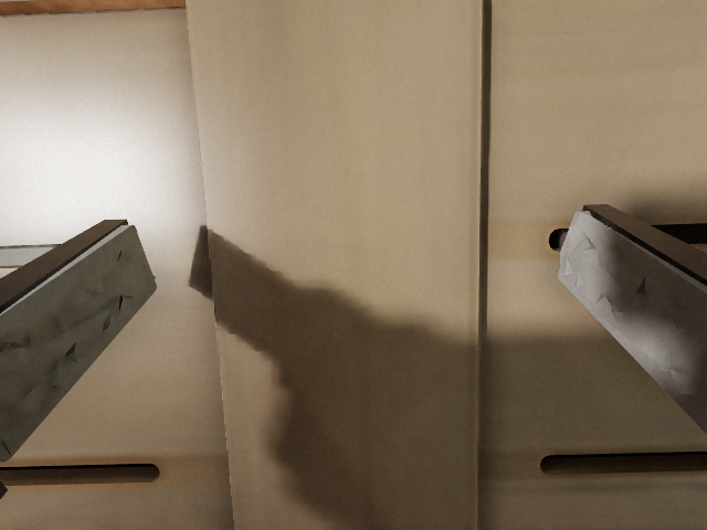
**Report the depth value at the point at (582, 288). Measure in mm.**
66 mm

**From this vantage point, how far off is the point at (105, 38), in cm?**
8.0 cm

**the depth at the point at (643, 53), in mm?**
79 mm

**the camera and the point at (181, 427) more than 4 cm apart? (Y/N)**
Y

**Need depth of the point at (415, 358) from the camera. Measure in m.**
0.084 m

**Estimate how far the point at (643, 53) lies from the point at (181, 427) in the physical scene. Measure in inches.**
5.5 in

